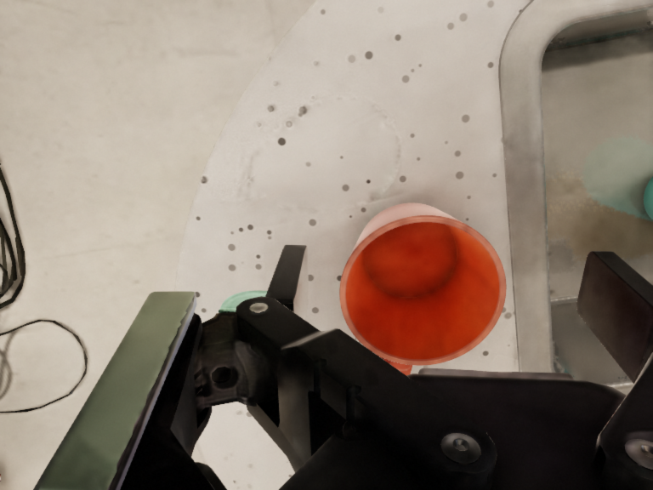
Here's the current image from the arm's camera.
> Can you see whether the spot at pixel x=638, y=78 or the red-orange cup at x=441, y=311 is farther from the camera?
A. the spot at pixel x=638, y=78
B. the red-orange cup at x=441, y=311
A
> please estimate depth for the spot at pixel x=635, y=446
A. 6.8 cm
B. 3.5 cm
A
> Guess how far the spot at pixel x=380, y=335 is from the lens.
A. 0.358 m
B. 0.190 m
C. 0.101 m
B
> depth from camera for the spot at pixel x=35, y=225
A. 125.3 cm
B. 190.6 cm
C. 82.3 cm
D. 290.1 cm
C
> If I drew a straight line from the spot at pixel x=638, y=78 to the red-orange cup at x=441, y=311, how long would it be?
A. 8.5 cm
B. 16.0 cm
B
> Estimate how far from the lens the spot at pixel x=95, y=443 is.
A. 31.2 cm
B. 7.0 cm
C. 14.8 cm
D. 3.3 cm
B
